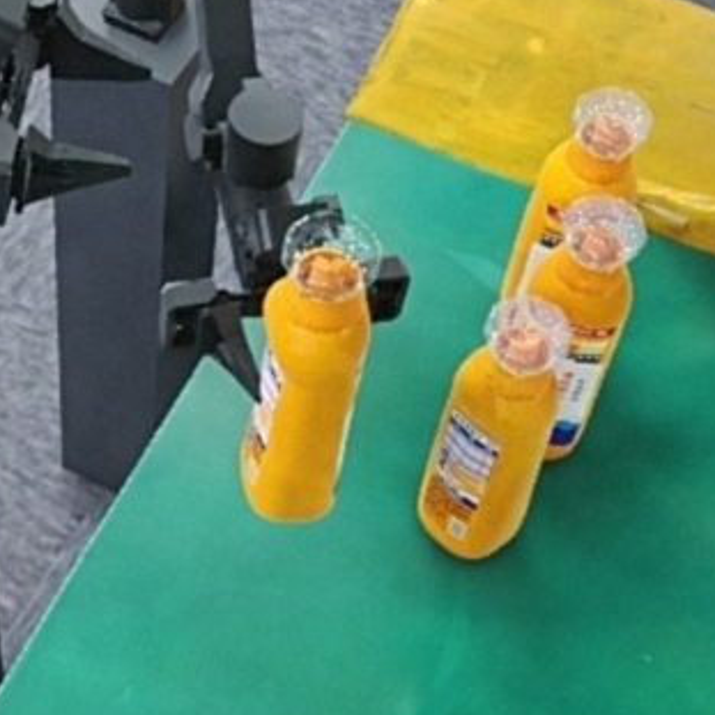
the clear bottle cap at pixel x=610, y=109 - width - 0.06 m
camera range to the clear bottle cap at pixel x=610, y=109 - 1.42 m
